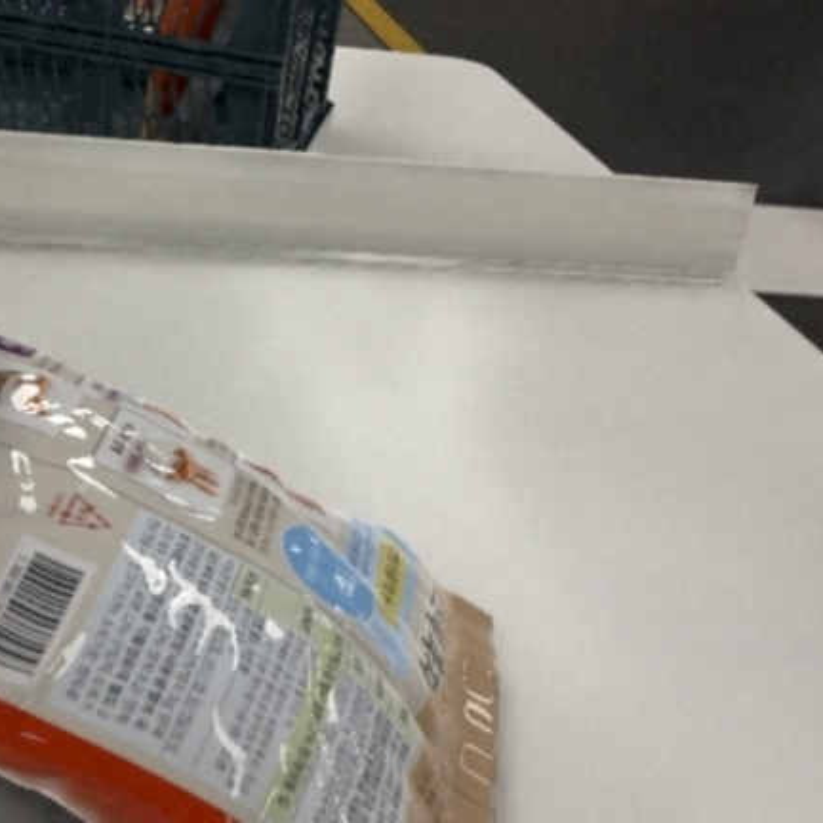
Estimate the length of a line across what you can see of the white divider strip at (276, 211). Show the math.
Physical size ≈ 4.7 cm
Edges: (273, 256), (281, 150)
Size in pixels = √((281 − 273)² + (256 − 150)²) = 106 px
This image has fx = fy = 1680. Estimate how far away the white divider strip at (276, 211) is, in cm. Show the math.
Distance = focal length × physical size ÷ size in pixels = 1680 × 4.7 ÷ 106 = 74.5 cm
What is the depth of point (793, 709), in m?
0.46
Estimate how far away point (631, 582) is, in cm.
51.7
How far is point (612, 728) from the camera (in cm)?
44.3
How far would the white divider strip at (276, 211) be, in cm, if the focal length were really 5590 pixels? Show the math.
Distance = focal length × physical size ÷ size in pixels = 5590 × 4.7 ÷ 106 = 247.9 cm
